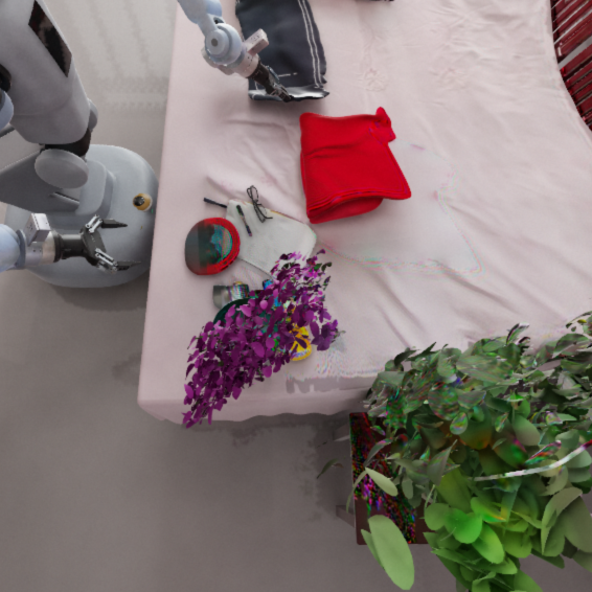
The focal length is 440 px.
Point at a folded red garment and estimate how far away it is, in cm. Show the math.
Location: (347, 162)
Opposite edges: (300, 170), (391, 151)
Span in the image = √((391 − 300)² + (170 − 151)²) = 93 px
Real span ≈ 28.7 cm
Distance from the camera = focal length × real span / span in the image = 440 × 28.7 / 93 = 135.8 cm
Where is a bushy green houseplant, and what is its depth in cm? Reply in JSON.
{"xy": [508, 482], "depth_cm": 68.2}
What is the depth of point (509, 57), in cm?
167.5
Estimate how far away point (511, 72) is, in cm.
164.8
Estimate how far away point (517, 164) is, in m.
1.469
